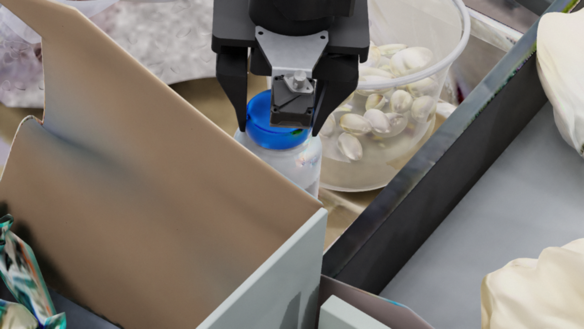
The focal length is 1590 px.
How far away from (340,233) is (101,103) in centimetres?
33.9

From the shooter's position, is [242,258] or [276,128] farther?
[276,128]

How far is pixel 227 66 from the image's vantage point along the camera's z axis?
1038mm

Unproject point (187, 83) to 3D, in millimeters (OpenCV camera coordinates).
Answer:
(-88, -69, 1345)

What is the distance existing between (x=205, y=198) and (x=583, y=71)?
1.180ft

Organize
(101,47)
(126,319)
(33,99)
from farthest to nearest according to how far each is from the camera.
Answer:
(33,99) > (126,319) > (101,47)

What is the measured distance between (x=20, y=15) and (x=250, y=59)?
165mm

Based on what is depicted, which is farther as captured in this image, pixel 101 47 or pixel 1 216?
pixel 1 216

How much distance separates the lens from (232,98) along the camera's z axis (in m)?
1.06

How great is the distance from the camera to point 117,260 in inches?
39.92

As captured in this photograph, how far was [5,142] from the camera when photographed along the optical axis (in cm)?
128.2

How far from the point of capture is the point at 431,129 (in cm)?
126.8

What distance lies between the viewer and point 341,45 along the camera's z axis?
1.02 metres

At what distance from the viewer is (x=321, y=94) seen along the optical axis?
1063 millimetres

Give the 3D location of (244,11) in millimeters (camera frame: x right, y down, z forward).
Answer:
(-31, -100, 1036)

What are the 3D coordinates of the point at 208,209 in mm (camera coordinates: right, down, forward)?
(-49, 26, 935)

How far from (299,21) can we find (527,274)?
0.22m

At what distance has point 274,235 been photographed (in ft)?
3.00

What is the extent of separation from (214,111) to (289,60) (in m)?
0.33

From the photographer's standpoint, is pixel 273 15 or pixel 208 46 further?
pixel 208 46

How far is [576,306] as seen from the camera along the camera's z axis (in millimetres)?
1016

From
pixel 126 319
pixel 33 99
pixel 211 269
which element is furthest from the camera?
pixel 33 99

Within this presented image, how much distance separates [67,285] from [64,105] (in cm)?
16.2
